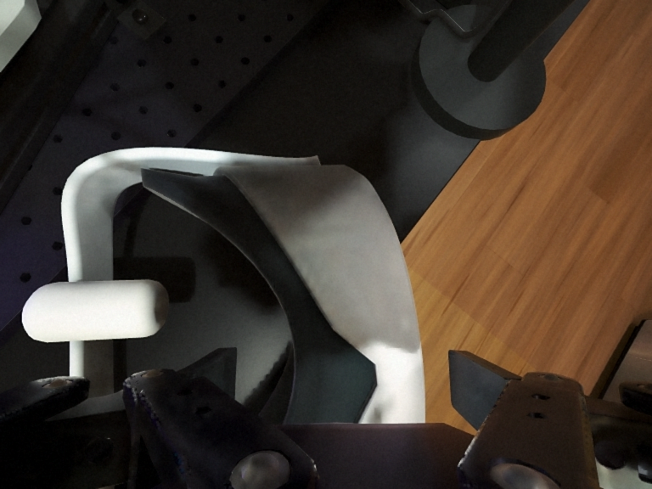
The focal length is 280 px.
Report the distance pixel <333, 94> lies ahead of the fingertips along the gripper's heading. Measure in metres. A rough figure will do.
0.07
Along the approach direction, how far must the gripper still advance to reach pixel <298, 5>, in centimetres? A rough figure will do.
6
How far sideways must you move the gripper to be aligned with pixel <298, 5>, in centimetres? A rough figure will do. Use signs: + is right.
-3
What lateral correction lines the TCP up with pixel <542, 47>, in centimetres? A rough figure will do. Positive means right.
19
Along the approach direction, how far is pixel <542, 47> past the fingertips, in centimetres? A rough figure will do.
9
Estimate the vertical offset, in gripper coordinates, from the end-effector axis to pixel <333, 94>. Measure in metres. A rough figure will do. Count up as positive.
0.19
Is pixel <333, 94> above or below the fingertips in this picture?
above
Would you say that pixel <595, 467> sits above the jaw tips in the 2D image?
no
